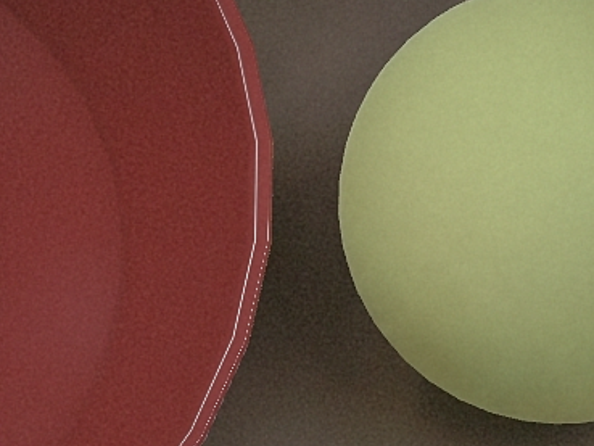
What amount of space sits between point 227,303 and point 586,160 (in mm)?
57

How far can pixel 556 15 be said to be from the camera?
1.945 ft

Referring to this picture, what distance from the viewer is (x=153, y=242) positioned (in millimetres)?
621

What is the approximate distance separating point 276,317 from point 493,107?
74 millimetres

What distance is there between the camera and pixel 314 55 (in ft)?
2.160

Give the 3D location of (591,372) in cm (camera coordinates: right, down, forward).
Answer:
(4.2, 2.1, 59.0)

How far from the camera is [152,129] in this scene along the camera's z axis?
2.052ft

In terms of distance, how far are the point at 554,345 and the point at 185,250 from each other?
2.40 inches

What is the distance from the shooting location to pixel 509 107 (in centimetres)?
58.3

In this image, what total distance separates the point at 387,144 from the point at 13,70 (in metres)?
0.077

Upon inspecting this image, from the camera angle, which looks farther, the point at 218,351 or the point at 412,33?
the point at 412,33

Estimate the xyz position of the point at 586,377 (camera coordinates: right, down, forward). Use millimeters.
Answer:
(42, 22, 591)

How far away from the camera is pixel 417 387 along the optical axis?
2.094 ft

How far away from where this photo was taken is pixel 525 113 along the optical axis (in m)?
0.582

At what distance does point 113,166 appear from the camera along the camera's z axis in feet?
2.077

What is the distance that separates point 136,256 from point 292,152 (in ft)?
0.132

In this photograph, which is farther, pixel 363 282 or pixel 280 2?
pixel 280 2

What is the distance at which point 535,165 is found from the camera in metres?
0.580

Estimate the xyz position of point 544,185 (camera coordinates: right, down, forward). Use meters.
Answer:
(0.035, -0.005, 0.579)
